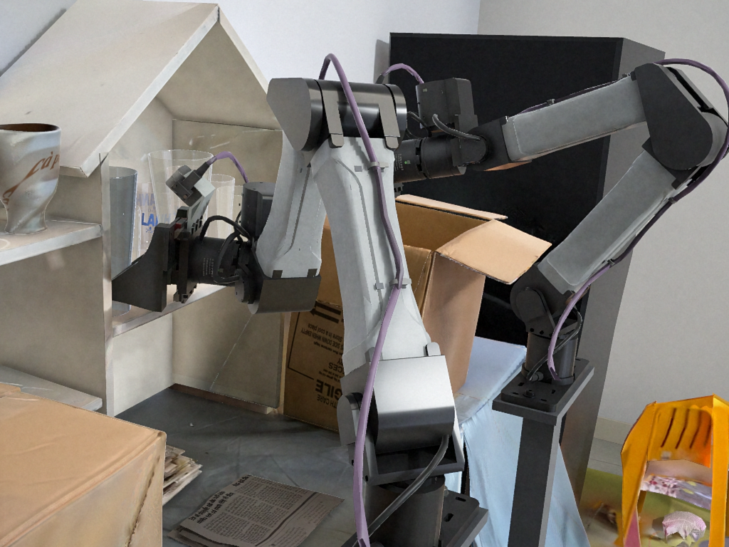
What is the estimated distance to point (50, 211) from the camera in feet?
2.88

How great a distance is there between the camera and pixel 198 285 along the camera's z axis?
107.4 centimetres

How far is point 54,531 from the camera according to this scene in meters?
0.42

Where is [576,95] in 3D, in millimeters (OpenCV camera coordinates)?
(258, -217, 950)

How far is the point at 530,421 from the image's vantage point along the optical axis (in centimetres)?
102.5

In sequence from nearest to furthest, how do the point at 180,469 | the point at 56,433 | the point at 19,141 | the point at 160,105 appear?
the point at 56,433, the point at 19,141, the point at 180,469, the point at 160,105

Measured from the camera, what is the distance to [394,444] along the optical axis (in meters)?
0.59

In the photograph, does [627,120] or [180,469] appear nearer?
[627,120]

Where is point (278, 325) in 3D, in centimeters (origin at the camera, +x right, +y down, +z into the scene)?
(-14.1, 8.5, 128.3)

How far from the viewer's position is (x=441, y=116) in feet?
3.41

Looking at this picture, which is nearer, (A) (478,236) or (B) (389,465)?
(B) (389,465)

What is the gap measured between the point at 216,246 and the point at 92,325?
16.6 cm

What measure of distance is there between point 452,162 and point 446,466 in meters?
0.53

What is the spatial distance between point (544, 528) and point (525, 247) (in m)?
0.47

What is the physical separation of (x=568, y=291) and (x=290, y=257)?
35.8 centimetres

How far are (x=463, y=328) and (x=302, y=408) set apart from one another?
336mm

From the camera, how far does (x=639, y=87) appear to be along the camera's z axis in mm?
856

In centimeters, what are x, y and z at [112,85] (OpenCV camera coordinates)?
(-29.1, -21.8, 90.2)

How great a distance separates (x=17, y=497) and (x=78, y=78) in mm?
628

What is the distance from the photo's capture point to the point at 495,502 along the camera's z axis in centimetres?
154.6

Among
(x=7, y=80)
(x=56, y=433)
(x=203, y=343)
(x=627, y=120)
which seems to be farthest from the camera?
(x=203, y=343)

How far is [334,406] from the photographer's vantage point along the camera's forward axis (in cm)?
129.4

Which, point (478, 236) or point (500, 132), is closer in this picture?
point (500, 132)
